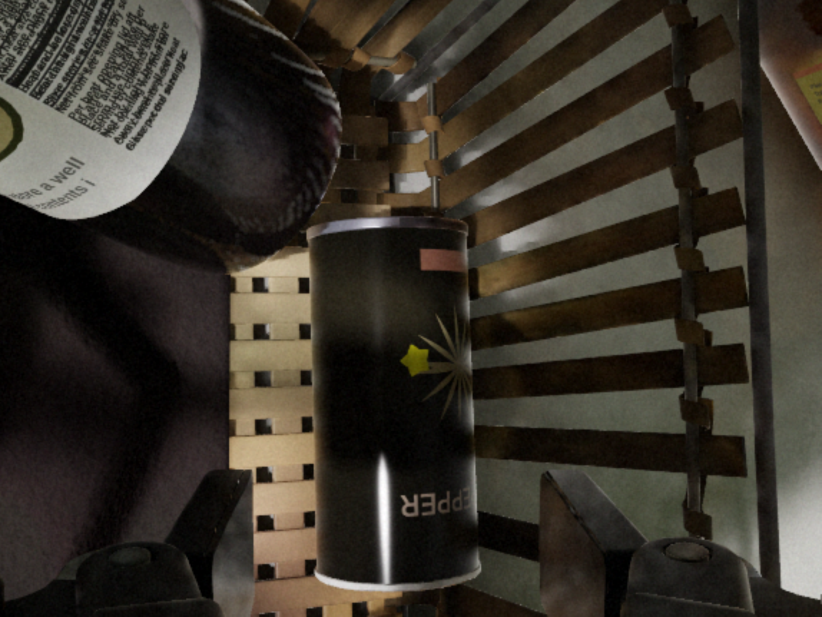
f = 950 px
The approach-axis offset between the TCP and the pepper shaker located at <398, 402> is 0.072 m.
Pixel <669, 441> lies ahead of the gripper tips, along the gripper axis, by 0.058 m.
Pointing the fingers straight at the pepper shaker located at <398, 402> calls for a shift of 0.003 m to the right and 0.004 m up.
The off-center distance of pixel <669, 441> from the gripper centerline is 0.062 m to the right.
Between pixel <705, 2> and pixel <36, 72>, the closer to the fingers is pixel <36, 72>.
